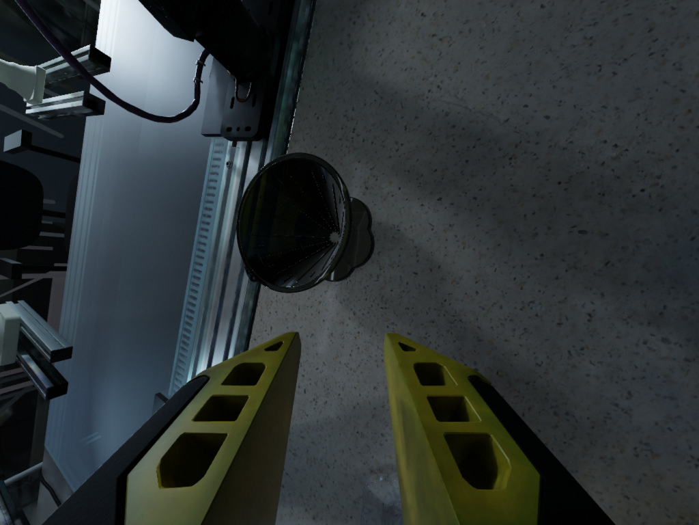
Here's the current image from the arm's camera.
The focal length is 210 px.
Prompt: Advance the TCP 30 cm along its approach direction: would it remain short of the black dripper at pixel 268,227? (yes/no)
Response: No.

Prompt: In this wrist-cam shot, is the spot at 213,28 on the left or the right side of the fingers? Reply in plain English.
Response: Easy: left.

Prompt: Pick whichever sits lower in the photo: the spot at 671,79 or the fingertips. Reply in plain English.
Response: In the photo, the fingertips appear lower than the spot at 671,79.

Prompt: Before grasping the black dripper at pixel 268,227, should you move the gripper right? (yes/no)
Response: No.

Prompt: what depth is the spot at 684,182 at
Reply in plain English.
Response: About 13.7 cm from the camera.

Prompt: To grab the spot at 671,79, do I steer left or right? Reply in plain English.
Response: Pretty sure it's right.

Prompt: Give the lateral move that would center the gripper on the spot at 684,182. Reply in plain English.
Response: 22.6 cm to the right, roughly.

